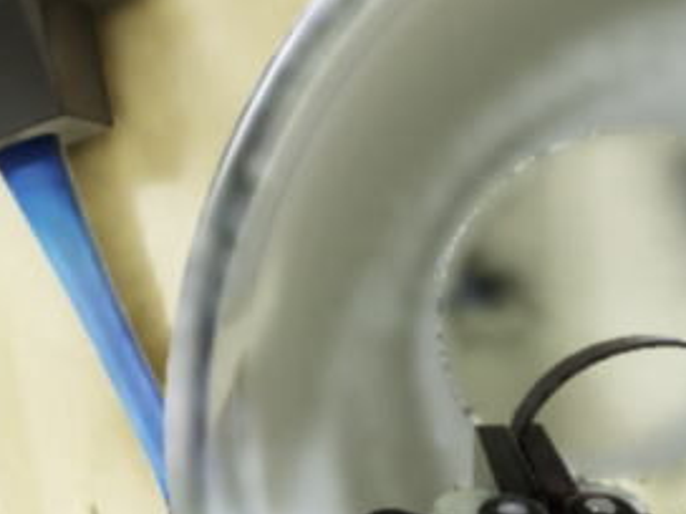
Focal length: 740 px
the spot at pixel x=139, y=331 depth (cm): 27
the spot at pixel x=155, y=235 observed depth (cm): 27
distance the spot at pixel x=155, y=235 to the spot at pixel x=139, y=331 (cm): 4
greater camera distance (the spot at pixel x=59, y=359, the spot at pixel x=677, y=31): spot at pixel x=59, y=359
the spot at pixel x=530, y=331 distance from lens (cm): 27
